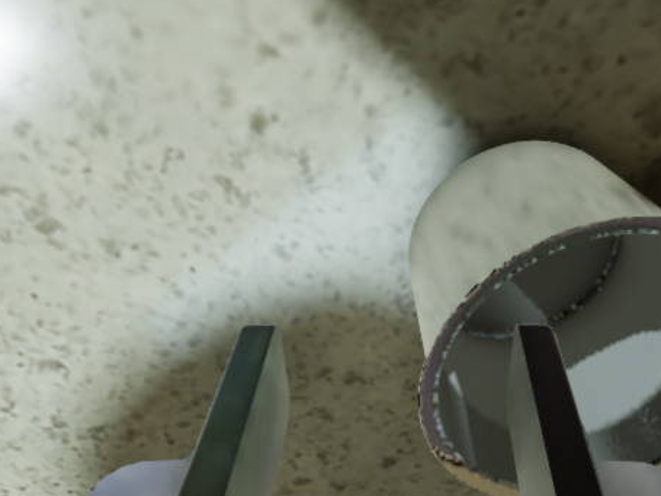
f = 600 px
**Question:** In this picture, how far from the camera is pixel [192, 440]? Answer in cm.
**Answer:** 27.3 cm

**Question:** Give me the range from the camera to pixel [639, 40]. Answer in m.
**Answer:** 0.193 m

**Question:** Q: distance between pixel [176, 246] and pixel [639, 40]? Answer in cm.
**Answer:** 17.6 cm

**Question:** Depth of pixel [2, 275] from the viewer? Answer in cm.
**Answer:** 23.0 cm

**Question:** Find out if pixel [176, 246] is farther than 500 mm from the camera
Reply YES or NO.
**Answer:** NO

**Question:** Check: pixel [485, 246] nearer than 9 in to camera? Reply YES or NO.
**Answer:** YES

